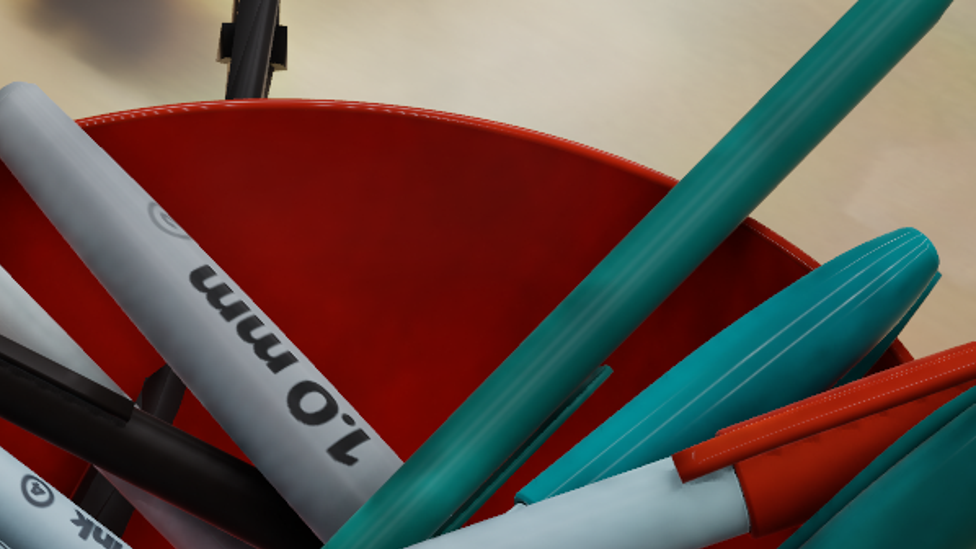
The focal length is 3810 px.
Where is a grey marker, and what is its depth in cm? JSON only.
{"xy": [255, 394], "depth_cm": 41.5}
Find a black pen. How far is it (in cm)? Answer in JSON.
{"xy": [257, 504], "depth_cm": 42.1}
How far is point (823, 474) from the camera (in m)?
0.383
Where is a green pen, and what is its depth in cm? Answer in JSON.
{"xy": [480, 427], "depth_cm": 40.6}
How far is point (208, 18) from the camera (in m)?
0.603
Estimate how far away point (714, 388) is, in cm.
39.8
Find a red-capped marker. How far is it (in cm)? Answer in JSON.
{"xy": [612, 541], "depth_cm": 38.5}
